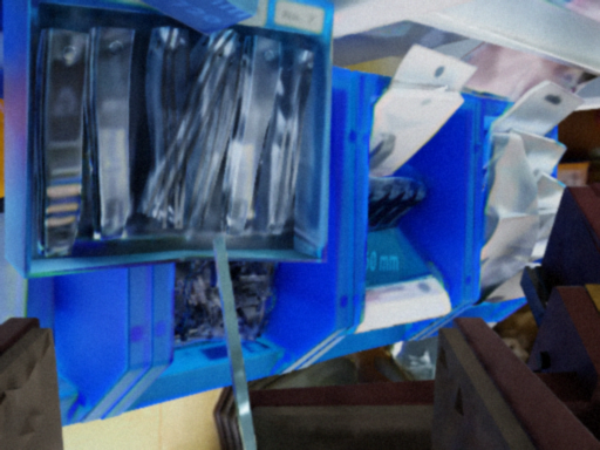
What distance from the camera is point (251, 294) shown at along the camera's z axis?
0.350 m

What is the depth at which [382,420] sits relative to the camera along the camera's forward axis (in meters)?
0.119

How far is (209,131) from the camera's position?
0.238 metres

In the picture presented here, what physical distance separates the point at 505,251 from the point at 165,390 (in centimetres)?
26.5

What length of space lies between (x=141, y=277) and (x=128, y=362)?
36 mm

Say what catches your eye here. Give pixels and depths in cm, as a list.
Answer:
- white carded package (393, 130): 35.9 cm

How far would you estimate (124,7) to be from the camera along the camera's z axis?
0.205 m

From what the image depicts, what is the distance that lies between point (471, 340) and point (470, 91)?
1.259 feet

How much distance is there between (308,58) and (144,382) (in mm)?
158

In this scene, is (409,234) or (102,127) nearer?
(102,127)

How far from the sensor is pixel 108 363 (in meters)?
0.266

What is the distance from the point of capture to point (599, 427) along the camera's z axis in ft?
0.410

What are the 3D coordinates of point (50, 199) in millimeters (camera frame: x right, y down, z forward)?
(-81, -8, 201)

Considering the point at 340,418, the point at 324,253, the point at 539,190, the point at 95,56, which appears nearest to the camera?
the point at 340,418

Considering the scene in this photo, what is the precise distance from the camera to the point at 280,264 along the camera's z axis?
1.190ft

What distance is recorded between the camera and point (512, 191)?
426mm

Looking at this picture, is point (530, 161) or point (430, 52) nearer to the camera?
point (430, 52)

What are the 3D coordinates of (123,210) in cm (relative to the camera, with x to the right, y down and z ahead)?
(-6.4, -0.5, 22.4)
